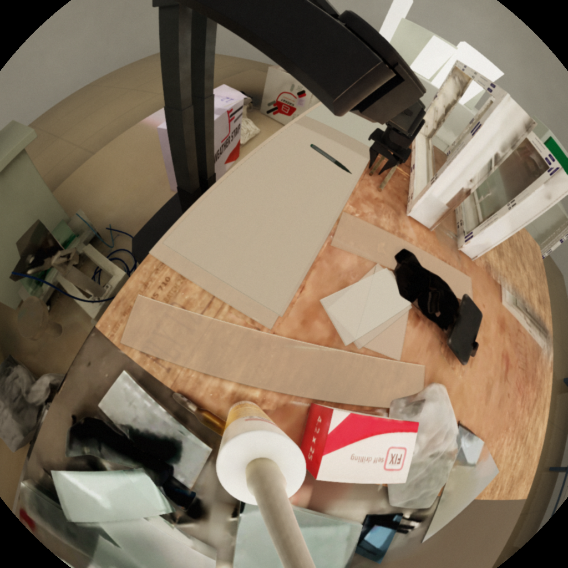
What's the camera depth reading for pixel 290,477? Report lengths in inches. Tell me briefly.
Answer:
Depth: 4.0 inches.
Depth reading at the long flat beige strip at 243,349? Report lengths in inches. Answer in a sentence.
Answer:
I'd say 13.1 inches.
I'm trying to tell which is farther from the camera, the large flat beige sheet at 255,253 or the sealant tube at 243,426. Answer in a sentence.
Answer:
The large flat beige sheet sits farther back.
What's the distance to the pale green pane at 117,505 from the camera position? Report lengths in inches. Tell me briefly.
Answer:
Depth: 6.9 inches.
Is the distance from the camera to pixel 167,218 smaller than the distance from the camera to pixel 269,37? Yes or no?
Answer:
No.
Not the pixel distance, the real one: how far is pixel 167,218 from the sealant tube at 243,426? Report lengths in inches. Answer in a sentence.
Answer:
It comes to 49.4 inches.
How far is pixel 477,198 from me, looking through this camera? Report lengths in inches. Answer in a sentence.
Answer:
It's about 20.9 inches away.
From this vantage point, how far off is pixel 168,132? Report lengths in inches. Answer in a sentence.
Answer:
It's about 23.2 inches away.
